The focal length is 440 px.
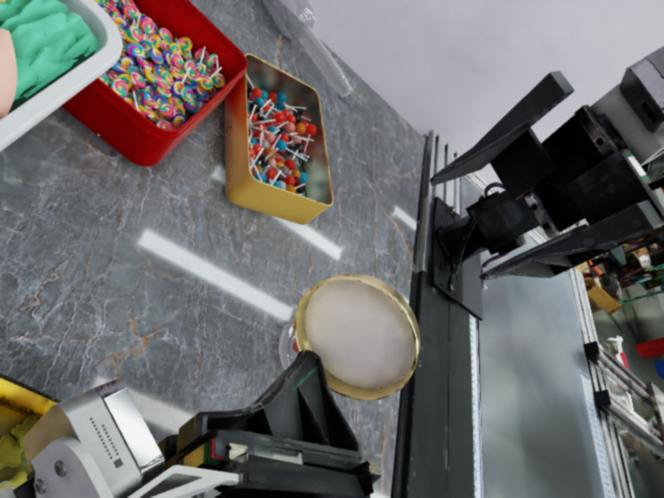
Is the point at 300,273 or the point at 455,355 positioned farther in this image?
the point at 455,355

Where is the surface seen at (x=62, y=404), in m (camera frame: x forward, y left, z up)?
(0.155, 0.095, -0.055)

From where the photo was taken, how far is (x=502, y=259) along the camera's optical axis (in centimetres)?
87.0

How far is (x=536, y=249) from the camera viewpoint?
0.335 metres

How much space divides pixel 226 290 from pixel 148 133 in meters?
0.161

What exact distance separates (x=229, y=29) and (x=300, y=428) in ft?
1.837

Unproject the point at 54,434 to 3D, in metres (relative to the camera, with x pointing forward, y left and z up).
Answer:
(0.158, 0.100, -0.067)

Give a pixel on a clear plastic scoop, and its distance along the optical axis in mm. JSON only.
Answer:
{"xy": [283, 11], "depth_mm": 662}

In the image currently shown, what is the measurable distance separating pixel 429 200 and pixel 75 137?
55.9 cm

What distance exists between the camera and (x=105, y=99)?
378 millimetres

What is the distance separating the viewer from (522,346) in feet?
2.536

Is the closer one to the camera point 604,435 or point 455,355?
point 455,355

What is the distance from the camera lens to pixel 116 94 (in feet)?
1.220

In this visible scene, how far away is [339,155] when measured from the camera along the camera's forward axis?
2.167 ft

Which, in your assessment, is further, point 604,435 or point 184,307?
point 604,435

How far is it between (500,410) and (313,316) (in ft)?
1.541

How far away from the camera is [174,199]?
43.9 cm

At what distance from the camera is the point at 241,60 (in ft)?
1.685
